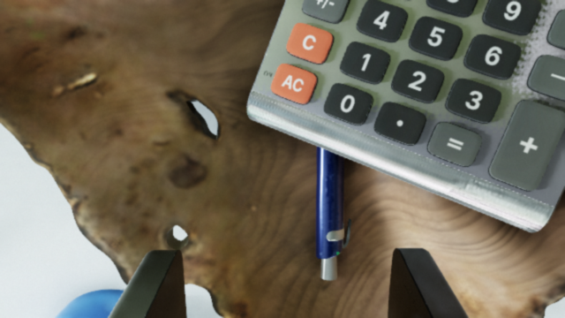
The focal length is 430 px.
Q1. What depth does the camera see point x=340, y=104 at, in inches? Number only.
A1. 5.5

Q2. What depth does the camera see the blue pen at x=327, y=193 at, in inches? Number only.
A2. 6.5

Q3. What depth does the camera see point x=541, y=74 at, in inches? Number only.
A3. 4.9

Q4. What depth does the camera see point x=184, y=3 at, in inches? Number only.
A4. 6.3

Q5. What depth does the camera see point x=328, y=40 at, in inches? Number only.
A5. 5.5

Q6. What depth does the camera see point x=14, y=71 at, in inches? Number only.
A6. 5.9

